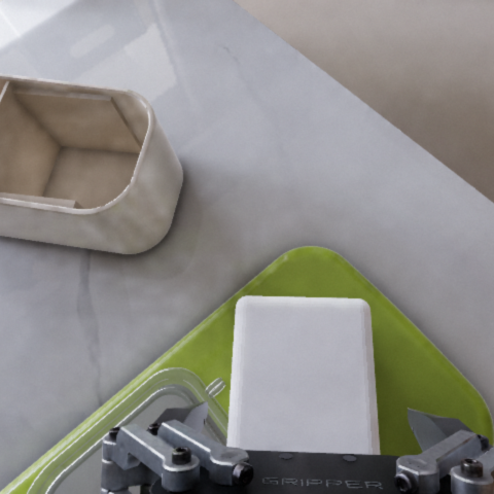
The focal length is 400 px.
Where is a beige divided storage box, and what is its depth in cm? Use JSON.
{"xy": [114, 175], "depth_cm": 42.3}
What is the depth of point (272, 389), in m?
0.239
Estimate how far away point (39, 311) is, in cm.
38.1
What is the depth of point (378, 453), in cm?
22.7
